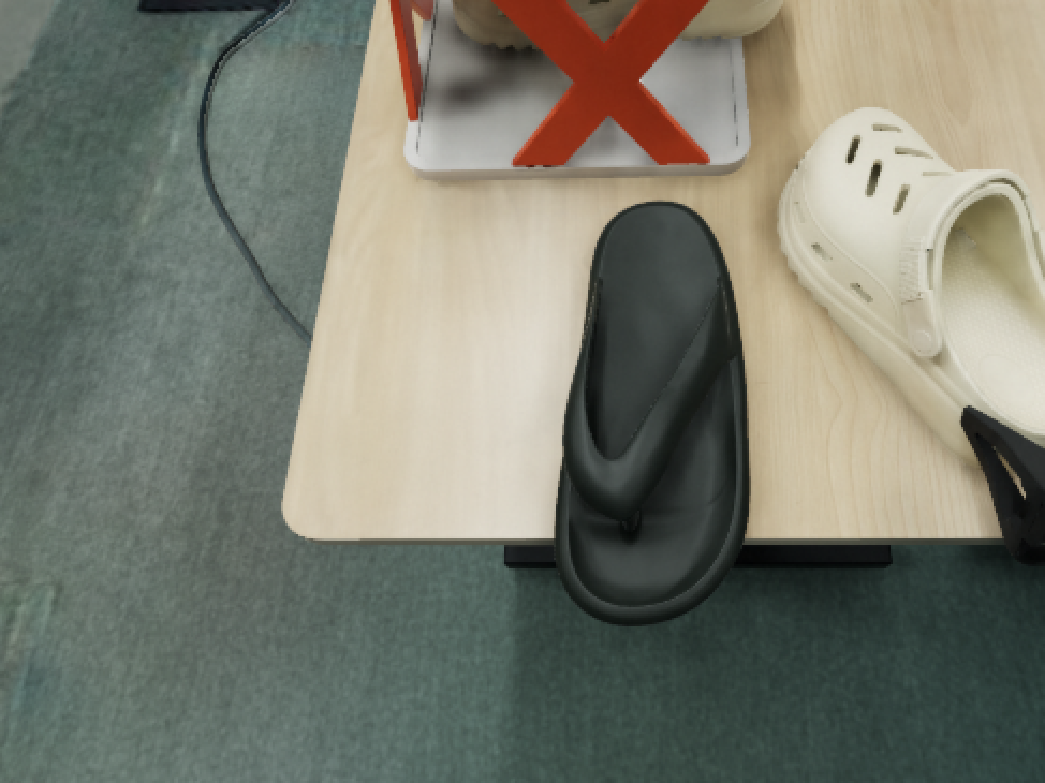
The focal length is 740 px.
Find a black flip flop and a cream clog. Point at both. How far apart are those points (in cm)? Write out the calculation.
Black flip flop: pixel (681, 378), depth ≈ 43.5 cm
Cream clog: pixel (975, 348), depth ≈ 45.9 cm
Difference in the image plane ≈ 18.5 cm
Depth difference = 45.9 − 43.5 = 2.4 cm
Straight-line distance = √(difference in the image plane² + depth difference²) = √(18.5² + 2.4²) = 18.7 cm
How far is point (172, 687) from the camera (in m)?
1.032
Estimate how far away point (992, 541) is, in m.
0.447
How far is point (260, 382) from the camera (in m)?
1.211
